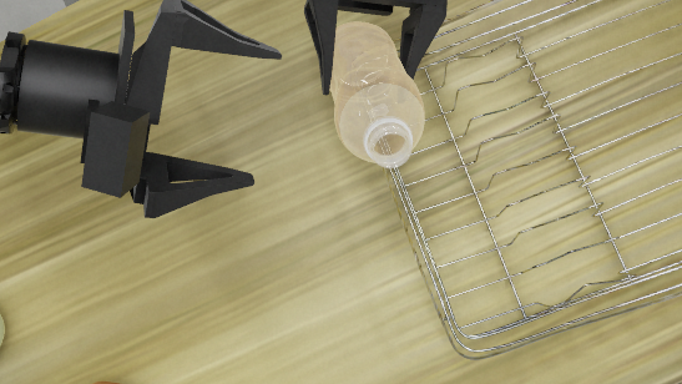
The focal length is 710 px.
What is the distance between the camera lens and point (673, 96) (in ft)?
2.53

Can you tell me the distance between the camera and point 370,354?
2.467ft

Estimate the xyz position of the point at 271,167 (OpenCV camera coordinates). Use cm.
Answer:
(-7.7, -2.7, 77.6)

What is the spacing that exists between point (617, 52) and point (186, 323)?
0.55m

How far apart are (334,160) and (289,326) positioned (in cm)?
18.1

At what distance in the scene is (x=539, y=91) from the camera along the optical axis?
2.544 ft

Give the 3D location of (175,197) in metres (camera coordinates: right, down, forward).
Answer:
(-0.107, 0.003, 0.458)

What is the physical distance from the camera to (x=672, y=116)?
0.77 meters

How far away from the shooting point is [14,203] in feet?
2.56

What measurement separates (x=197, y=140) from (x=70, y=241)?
0.579 feet

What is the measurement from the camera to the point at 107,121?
0.35 meters

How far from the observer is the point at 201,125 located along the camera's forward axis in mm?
783

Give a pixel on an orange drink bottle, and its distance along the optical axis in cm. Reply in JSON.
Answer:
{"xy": [393, 106], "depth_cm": 46.1}

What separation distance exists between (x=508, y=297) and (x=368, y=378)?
0.17 metres

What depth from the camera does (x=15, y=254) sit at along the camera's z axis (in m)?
0.78
